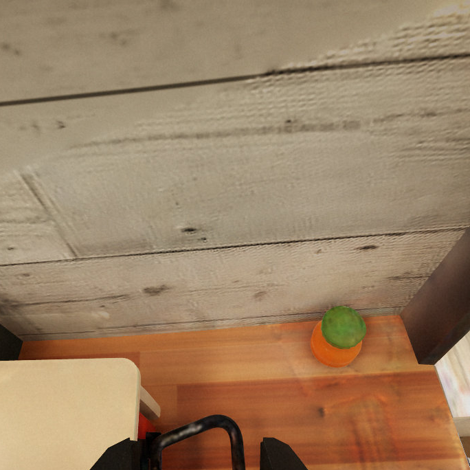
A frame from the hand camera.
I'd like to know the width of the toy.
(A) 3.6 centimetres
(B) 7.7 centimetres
A

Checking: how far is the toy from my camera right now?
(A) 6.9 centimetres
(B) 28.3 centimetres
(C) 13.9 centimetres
B

